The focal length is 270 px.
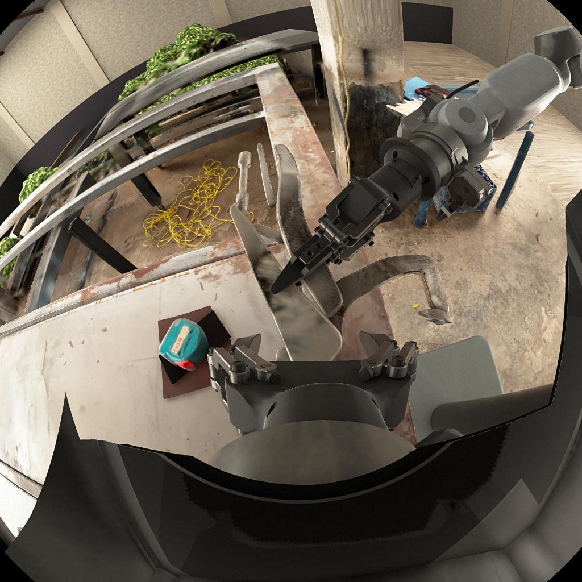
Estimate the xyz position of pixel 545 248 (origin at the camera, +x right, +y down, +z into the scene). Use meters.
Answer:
(1.713, -0.285, 1.198)

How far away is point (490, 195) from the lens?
1289 mm

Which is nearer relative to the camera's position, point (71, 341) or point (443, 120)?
point (443, 120)

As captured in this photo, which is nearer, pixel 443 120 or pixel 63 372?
pixel 443 120

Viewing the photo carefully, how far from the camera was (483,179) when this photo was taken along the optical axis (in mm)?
214

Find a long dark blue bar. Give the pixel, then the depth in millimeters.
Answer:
[529, 137], 821 millimeters

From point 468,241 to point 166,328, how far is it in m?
1.640

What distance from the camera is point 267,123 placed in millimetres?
574

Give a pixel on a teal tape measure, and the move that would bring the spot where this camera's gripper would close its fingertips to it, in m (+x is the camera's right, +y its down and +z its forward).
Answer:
(180, 348), offset (-0.157, 0.033, 0.075)

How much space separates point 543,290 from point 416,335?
941mm

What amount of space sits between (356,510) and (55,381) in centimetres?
65.1

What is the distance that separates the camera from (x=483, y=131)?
0.690 feet

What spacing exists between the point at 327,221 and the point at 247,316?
0.636ft

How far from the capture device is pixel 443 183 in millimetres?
243

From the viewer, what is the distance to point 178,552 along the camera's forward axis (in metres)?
0.013

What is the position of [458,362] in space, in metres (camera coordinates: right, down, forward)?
(0.659, 0.281, 0.884)

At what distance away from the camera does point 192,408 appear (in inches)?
12.37

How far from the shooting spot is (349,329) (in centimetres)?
32.1

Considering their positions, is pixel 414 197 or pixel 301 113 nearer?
pixel 414 197
